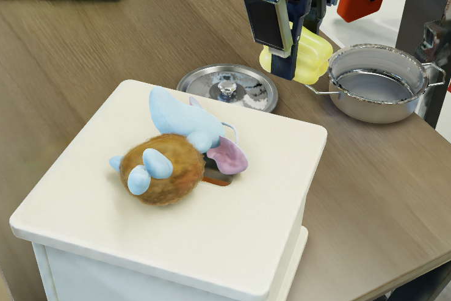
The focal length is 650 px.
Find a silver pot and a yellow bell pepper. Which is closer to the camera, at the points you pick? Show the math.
Silver pot: pixel (360, 72), depth ~ 67.8 cm
Yellow bell pepper: pixel (318, 55), depth ~ 55.6 cm
Compare the depths: 55.6 < 67.8
Closer: yellow bell pepper
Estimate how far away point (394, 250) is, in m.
0.512
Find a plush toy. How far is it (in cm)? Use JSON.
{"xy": [175, 149], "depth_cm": 35.4}
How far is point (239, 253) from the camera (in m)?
0.354
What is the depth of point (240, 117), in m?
0.438
